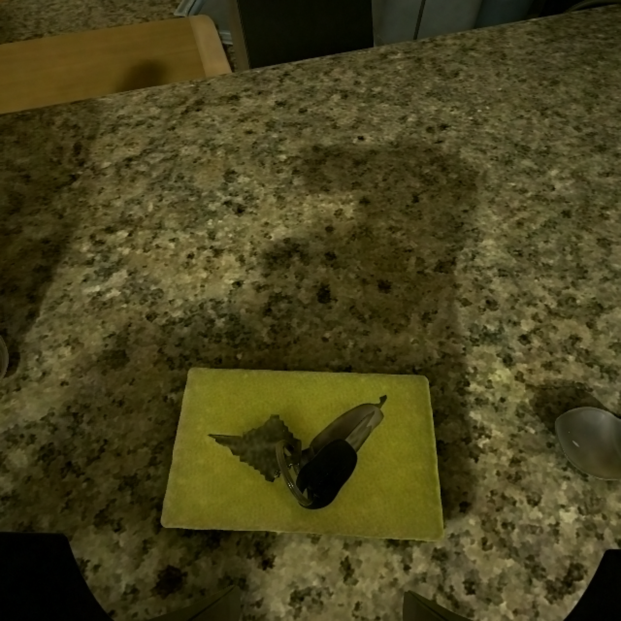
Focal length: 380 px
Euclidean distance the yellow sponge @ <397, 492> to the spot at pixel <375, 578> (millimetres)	39
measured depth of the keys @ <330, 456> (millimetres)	161
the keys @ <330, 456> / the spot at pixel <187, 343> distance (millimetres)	100
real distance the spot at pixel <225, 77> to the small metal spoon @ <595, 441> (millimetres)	357
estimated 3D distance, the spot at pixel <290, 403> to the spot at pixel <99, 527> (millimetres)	101
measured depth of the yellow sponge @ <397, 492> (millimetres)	160
